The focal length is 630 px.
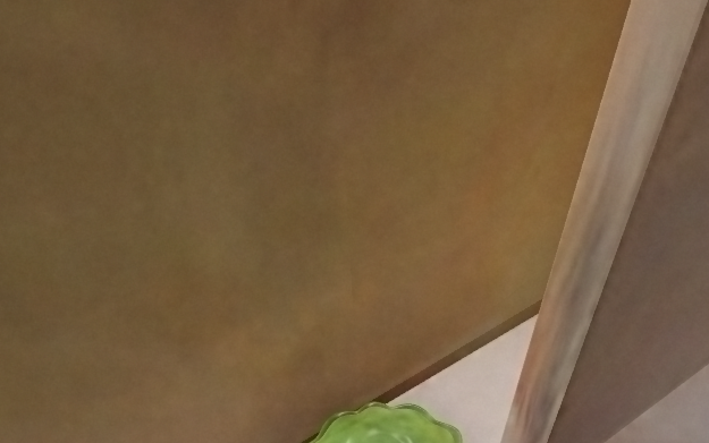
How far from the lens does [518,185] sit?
146 mm

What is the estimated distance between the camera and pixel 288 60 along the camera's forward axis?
0.092m

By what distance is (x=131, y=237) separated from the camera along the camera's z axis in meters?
0.094

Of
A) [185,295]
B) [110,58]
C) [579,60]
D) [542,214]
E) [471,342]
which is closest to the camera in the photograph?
[110,58]

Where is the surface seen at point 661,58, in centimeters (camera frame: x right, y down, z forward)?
(3.5, -1.9, 7.2)

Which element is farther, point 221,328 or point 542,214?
point 542,214

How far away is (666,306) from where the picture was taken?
0.117 meters

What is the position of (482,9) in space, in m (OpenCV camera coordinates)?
(0.022, -0.036, 0.107)

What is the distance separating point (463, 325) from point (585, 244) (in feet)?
0.267

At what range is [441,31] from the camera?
4.13 inches

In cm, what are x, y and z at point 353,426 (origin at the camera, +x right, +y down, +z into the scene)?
(0.0, 3.7, 11.3)

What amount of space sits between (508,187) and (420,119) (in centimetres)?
3.9

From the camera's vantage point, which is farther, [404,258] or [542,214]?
[542,214]

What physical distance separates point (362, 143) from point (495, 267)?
0.225 feet

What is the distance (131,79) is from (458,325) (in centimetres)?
11.6

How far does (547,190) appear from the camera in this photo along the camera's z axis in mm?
155

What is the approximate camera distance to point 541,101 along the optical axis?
13.2 cm

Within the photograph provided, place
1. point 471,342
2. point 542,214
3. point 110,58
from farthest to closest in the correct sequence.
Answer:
point 471,342 > point 542,214 > point 110,58

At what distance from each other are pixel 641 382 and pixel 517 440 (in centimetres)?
3.2

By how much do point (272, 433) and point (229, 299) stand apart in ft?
0.166

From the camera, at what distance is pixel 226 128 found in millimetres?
93

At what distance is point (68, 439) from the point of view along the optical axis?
11.2cm
